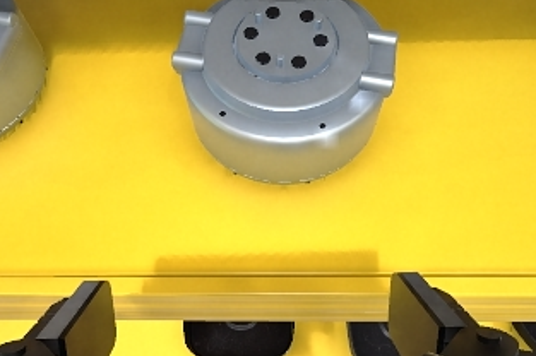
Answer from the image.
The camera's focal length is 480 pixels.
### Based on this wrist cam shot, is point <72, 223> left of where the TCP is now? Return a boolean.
true

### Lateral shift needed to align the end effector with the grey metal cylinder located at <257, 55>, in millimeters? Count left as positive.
-4

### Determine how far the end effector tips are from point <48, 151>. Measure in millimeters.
150

